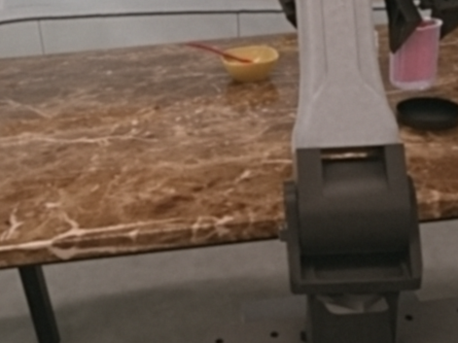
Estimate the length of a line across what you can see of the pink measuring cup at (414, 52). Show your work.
True size ≈ 5.0 cm
Opposite edges: (396, 51), (437, 55)
Size in the image = √((437 − 396)² + (55 − 51)²) = 41 px
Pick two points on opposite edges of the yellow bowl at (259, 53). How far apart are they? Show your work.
True size ≈ 8.6 cm
Opposite edges: (224, 66), (277, 60)
Size in the image = √((277 − 224)² + (66 − 60)²) = 53 px
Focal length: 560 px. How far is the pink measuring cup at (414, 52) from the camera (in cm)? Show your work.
Distance = focal length × true size / size in the image = 560 × 5.0 / 41 = 68.3 cm
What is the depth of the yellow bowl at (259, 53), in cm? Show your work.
Distance = focal length × true size / size in the image = 560 × 8.6 / 53 = 90.9 cm
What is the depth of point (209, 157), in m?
0.687
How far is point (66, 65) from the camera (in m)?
1.089
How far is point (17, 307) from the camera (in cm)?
154.9
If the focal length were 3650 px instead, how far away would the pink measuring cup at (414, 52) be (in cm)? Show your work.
Distance = focal length × true size / size in the image = 3650 × 5.0 / 41 = 445.1 cm
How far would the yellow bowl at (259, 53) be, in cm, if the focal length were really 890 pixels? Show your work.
Distance = focal length × true size / size in the image = 890 × 8.6 / 53 = 144.4 cm
